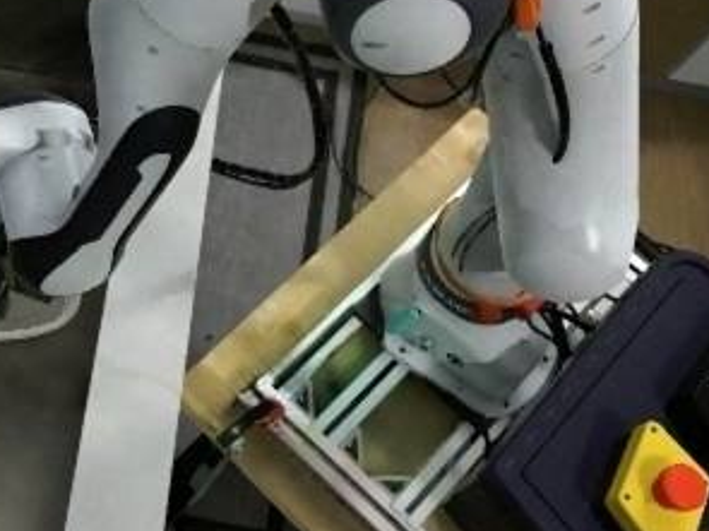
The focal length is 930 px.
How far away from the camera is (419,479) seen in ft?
3.475

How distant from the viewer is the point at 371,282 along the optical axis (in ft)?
3.763

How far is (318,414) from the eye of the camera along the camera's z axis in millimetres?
1092

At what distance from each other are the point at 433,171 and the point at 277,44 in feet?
3.486

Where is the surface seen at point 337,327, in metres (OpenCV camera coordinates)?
(-0.022, 0.074, 1.122)

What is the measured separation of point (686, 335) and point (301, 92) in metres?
1.329

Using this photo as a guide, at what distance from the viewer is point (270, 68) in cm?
218.5

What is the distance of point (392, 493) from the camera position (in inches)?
41.35

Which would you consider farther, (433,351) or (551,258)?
(433,351)

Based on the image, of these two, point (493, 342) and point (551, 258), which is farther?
point (493, 342)

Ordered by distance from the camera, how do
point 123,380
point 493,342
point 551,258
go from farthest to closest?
point 493,342 > point 123,380 > point 551,258

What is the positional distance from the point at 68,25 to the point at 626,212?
2.341ft

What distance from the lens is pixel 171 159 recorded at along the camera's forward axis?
687mm

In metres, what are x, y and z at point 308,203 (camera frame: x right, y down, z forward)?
(-0.103, -0.138, 2.072)

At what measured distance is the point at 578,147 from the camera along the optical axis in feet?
2.413

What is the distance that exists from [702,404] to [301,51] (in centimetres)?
51.0

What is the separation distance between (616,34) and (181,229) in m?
0.457

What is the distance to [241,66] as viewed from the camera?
2.165 metres

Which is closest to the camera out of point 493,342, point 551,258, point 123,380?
point 551,258

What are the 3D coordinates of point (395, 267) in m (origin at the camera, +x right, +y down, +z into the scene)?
(0.045, 0.003, 1.122)

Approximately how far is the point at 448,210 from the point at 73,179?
414 millimetres

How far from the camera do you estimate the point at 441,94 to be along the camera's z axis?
2300mm

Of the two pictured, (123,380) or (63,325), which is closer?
(123,380)
